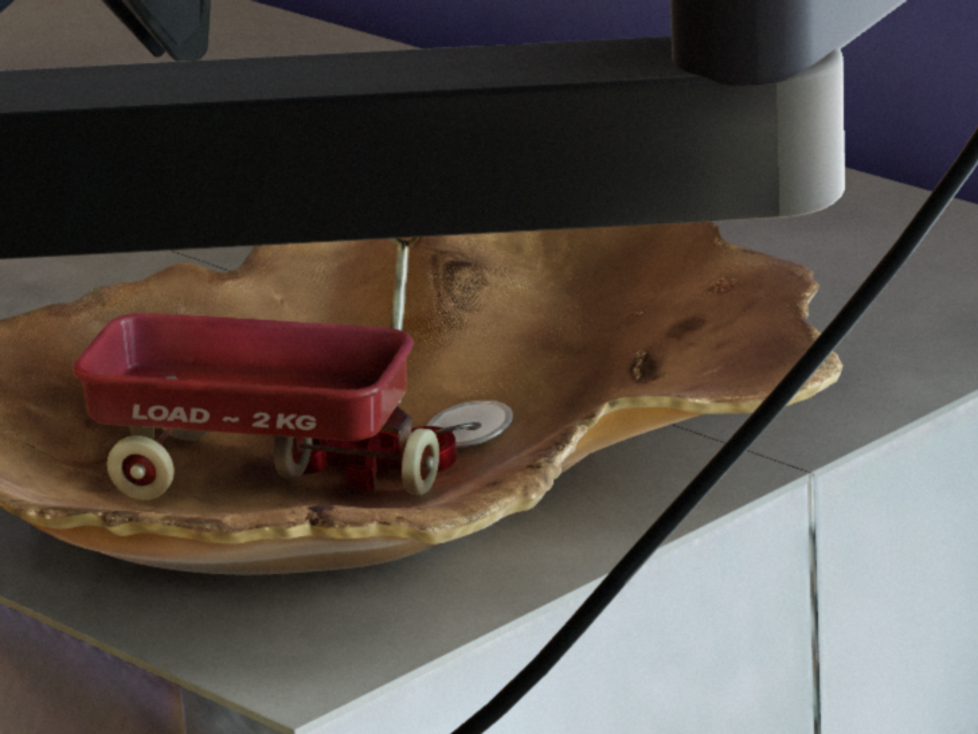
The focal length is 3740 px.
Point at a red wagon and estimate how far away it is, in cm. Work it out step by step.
Pixel: (211, 363)
Edges: (83, 393), (406, 366)
Size in the image = √((406 - 83)² + (393 - 366)²) = 324 px
True size ≈ 10.1 cm
Depth = focal length · true size / size in the image = 3740 · 10.1 / 324 = 116.6 cm
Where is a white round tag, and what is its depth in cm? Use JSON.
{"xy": [485, 420], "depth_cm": 121.7}
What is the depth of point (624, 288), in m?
1.263
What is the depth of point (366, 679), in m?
1.088
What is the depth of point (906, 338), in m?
1.300
